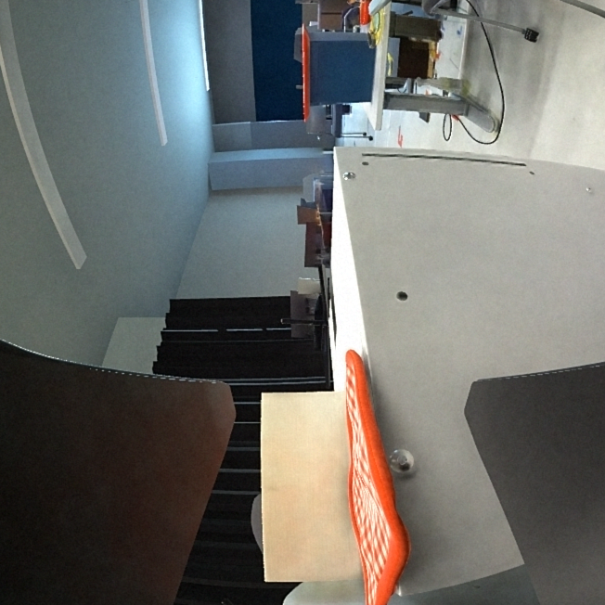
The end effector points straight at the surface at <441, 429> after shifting 37 millimeters to the right and 41 millimeters down.
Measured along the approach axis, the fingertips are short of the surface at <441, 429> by 25 millimeters.
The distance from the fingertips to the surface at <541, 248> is 179 millimeters.
